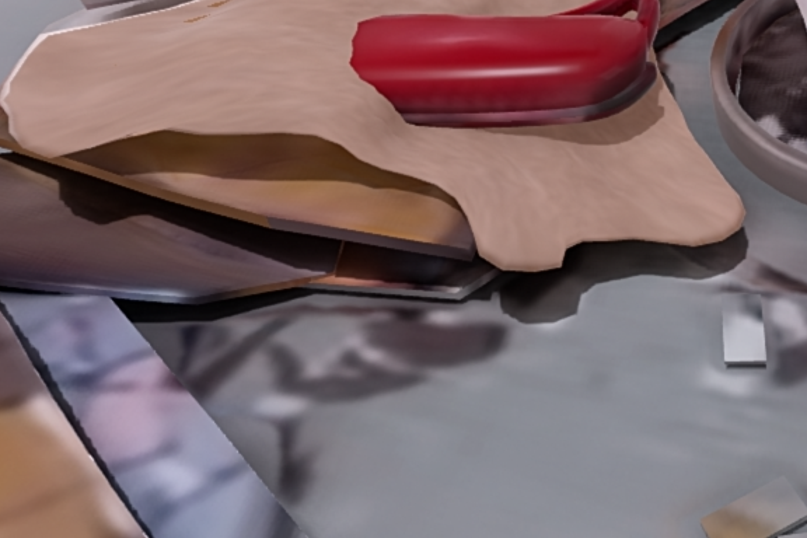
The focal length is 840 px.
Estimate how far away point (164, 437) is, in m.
0.16
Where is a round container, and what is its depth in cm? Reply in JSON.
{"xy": [760, 150], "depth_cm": 18.0}
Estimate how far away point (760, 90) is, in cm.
20.2
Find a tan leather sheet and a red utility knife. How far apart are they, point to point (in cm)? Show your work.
Tan leather sheet: pixel (605, 180), depth ≈ 18.1 cm
Red utility knife: pixel (523, 76), depth ≈ 17.9 cm
Gap in the image plane ≈ 2.8 cm
Depth gap = 18.1 - 17.9 = 0.2 cm
Straight-line distance = sqrt(gap in the image plane^2 + depth gap^2) = sqrt(2.8^2 + 0.2^2) = 2.8 cm
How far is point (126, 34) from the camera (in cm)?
21.5
